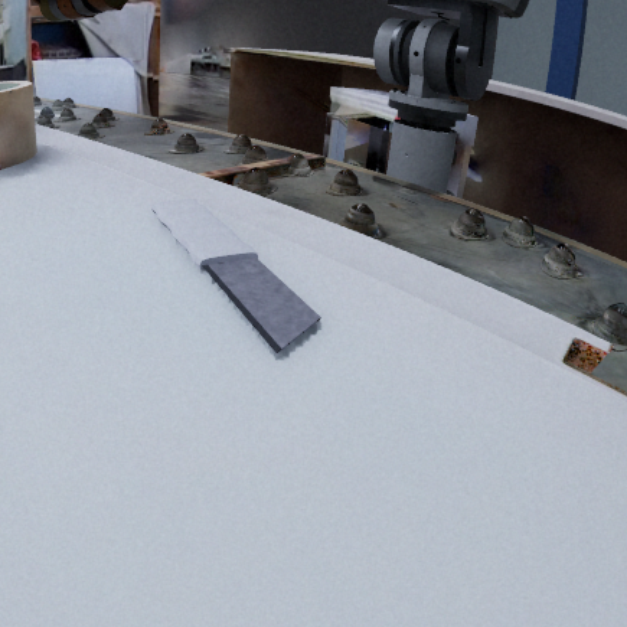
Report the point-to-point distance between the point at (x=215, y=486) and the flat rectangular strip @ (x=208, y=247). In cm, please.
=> 9
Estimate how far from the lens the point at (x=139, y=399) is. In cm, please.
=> 10
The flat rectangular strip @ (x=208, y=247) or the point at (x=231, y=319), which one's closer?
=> point at (x=231, y=319)
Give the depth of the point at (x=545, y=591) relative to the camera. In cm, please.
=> 7
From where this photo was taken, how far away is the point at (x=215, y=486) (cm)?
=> 8
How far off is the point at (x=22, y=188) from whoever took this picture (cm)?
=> 21
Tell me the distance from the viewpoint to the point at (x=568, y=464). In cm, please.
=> 10
